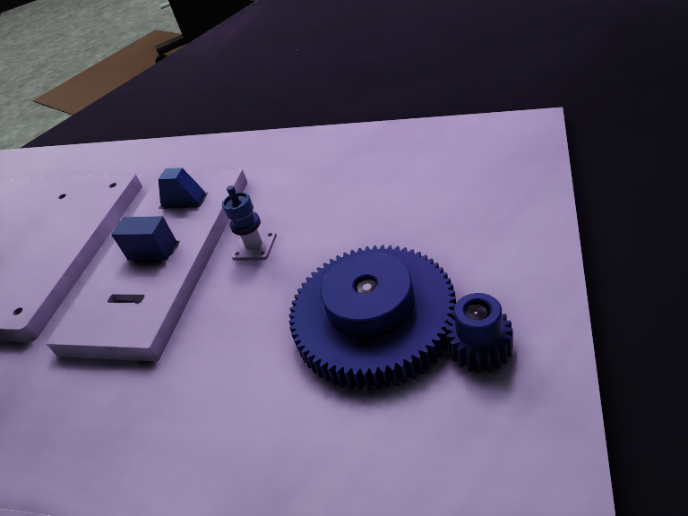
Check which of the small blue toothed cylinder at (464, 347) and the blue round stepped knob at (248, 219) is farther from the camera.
blue round stepped knob
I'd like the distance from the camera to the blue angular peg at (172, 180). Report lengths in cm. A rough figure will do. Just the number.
27
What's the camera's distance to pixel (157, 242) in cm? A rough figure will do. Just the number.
25
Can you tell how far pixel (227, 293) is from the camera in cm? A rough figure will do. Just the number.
25
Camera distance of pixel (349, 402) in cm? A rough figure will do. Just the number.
19
